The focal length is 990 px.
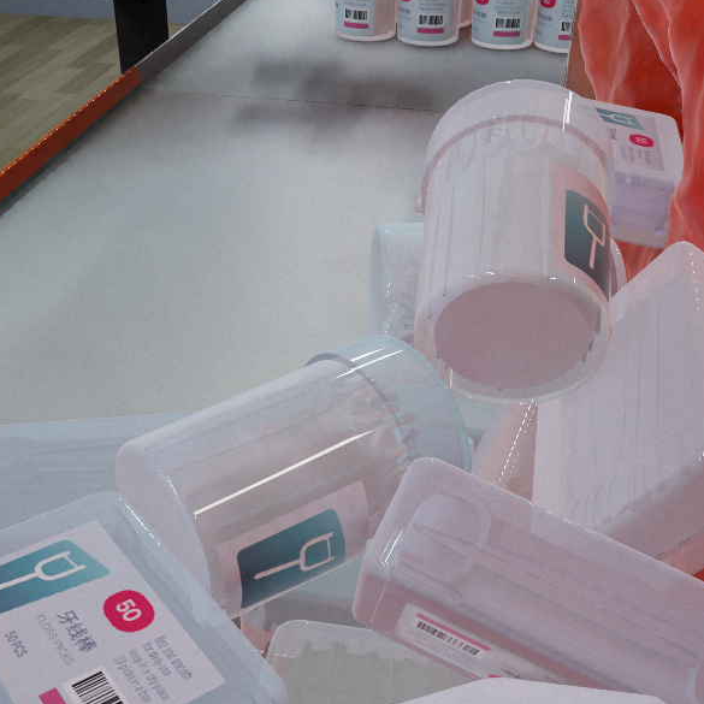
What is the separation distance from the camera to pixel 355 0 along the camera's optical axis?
2.576 feet

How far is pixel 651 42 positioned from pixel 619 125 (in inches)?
2.06

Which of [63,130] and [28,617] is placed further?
[63,130]

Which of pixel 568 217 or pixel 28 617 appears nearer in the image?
pixel 28 617

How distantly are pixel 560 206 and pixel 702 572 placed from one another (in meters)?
0.098

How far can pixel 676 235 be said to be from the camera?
300 millimetres

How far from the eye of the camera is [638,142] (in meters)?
0.388

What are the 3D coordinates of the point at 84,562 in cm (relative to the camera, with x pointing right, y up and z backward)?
(-6.0, -4.7, -21.8)

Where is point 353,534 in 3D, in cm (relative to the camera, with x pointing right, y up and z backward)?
(0.0, -4.3, -23.1)

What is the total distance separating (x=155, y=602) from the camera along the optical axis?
20.8cm

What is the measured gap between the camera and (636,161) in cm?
37.0

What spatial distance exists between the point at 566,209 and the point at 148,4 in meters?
0.901

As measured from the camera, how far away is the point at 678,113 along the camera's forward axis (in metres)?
0.427

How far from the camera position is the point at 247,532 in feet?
0.701

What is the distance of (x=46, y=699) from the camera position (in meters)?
0.185

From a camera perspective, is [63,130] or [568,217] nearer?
[568,217]

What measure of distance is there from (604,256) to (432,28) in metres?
0.578
